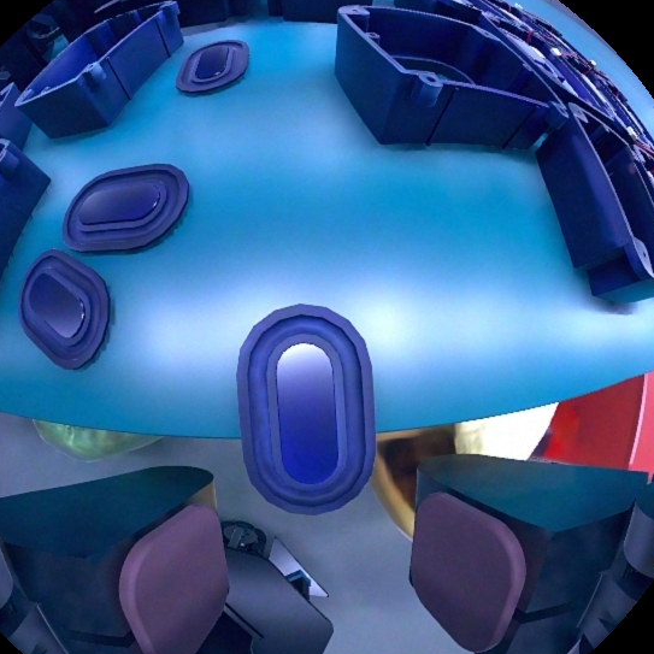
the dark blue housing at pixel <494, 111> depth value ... 0.066 m
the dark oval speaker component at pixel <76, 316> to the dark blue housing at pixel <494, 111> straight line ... 0.143 m
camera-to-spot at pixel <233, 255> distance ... 0.071 m
